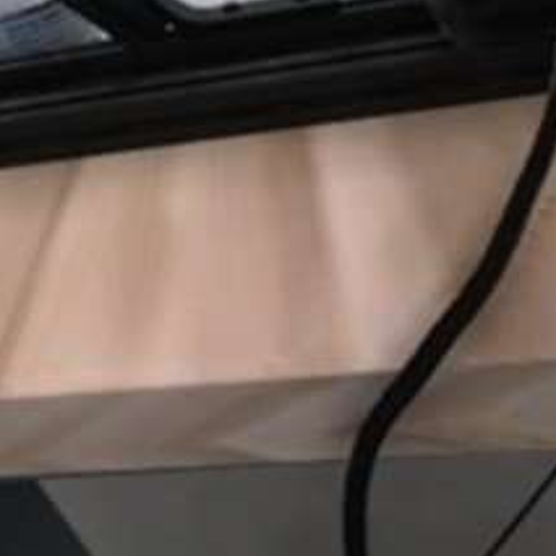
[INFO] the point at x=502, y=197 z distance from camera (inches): 7
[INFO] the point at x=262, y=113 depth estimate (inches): 9
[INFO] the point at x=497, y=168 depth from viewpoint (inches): 8
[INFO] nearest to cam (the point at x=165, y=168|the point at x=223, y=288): point at x=223, y=288
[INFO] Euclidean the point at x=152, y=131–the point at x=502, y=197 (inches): 5
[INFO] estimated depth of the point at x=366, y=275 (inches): 6
